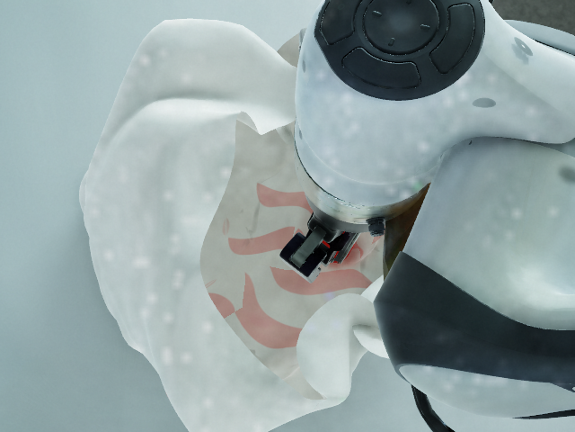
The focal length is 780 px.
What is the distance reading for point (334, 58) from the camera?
32.8 cm

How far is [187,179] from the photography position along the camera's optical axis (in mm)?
526

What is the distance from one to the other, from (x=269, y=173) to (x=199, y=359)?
0.943 feet

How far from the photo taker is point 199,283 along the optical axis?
1.657ft

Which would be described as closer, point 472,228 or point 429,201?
point 472,228

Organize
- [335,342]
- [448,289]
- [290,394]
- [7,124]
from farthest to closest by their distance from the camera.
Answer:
[7,124] → [335,342] → [290,394] → [448,289]

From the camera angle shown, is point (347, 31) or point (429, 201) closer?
point (347, 31)

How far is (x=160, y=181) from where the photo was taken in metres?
0.533

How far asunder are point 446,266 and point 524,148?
6.3 cm

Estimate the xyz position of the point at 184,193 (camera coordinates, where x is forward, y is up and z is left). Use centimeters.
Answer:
(52.4, 1.5, 6.9)

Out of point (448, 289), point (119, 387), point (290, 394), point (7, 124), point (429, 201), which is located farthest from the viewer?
point (7, 124)

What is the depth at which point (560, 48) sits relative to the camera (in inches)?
14.33

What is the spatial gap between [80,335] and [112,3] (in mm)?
344

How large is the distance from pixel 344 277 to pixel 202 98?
21.2cm

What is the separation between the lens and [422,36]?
0.321m

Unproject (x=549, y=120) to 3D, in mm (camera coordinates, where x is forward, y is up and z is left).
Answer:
(338, 42, -114)

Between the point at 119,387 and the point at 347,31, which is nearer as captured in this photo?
the point at 347,31

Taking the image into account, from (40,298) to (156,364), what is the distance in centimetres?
23.0

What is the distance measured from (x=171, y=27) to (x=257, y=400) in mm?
293

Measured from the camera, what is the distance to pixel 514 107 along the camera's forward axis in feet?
1.094

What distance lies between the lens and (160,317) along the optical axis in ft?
1.698

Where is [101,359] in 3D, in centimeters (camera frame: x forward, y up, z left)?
(71.3, -13.1, 17.0)

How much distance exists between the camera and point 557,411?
34.1cm
